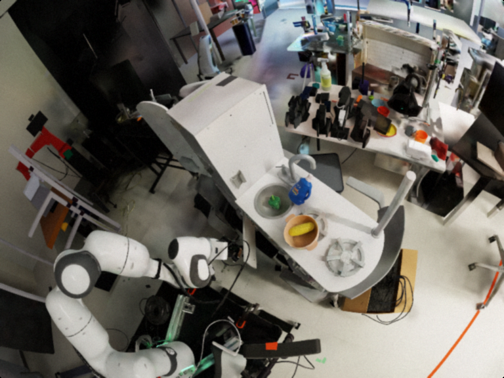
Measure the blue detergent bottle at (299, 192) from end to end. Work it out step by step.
Real size ≈ 9.8 cm
Edge pixels: (292, 202), (309, 181)
Size in pixels = √((309 − 292)² + (202 − 181)²) = 27 px
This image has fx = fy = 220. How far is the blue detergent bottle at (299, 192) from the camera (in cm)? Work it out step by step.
Depth = focal length × real size / size in pixels = 220 × 9.8 / 27 = 79.9 cm
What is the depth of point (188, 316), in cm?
80.1
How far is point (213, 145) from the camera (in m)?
0.666
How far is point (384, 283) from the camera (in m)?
1.013
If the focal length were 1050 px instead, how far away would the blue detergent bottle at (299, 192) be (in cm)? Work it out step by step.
Depth = focal length × real size / size in pixels = 1050 × 9.8 / 27 = 381.1 cm
